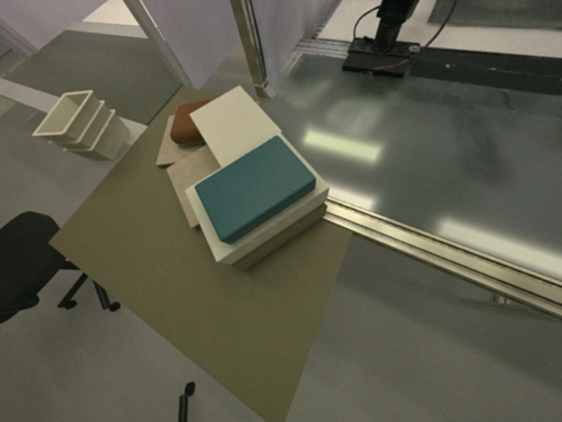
Q: Work out how long the teal-blue box at (265, 171) is.
1: 79 mm 2: 165 mm
A: 2
Q: Would a 49 mm slot accommodate the teal-blue box at (265, 171) widthwise?
1: No 2: Yes
A: 1
Q: As seen in the photo, which lies farther from the camera: the carton at (295, 228) or the teal-blue box at (265, 171)?
1: the carton 2: the teal-blue box
A: 1
